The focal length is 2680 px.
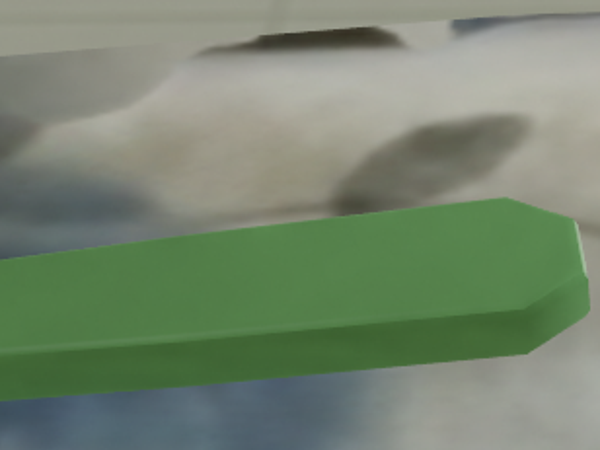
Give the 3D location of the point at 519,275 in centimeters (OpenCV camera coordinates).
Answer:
(1.9, 0.4, 23.6)

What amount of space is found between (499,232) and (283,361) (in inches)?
0.91

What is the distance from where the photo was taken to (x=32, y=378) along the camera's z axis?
237mm

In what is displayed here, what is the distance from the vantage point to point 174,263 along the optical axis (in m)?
0.243

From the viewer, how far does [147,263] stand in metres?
0.244

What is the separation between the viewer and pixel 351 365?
23.6 centimetres

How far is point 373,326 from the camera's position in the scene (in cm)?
23.4

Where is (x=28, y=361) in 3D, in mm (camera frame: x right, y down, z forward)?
(-24, 12, 236)

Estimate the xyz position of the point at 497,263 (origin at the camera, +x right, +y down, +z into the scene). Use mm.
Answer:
(18, 3, 238)

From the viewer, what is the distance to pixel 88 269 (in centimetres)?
24.4

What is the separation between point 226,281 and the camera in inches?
9.46

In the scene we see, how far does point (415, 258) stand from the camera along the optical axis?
9.45 inches

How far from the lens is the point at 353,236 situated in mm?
243
